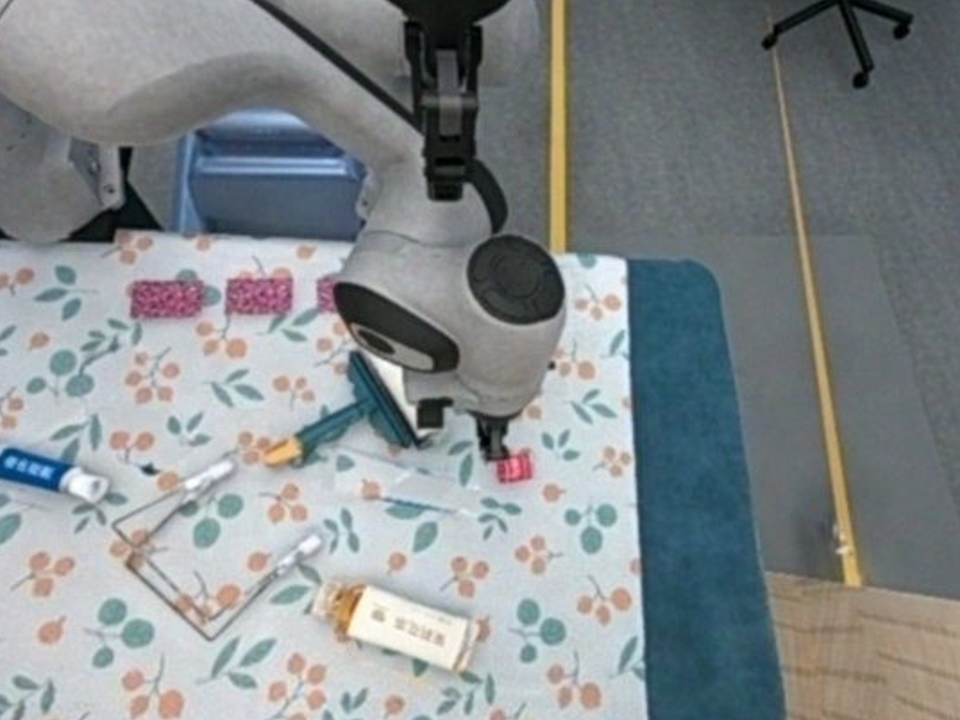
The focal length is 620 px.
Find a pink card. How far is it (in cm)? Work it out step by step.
Position in the image: (258, 293)
Opposite edges: (225, 296), (292, 296)
Size in the image = 292 - 225 = 67 px
True size ≈ 8.8 cm
Distance from the camera = focal length × true size / size in the image = 620 × 8.8 / 67 = 81.4 cm
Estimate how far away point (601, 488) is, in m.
0.845
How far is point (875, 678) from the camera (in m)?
0.878
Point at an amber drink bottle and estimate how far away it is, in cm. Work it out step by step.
Position in the image: (370, 615)
Opposite edges: (331, 601), (471, 648)
Size in the image = √((471 - 331)² + (648 - 601)²) = 148 px
True size ≈ 16.9 cm
Distance from the camera = focal length × true size / size in the image = 620 × 16.9 / 148 = 70.8 cm
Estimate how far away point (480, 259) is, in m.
0.420
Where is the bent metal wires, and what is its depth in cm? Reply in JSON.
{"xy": [308, 547], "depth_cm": 73.5}
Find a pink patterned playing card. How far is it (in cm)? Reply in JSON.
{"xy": [147, 301], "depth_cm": 82.7}
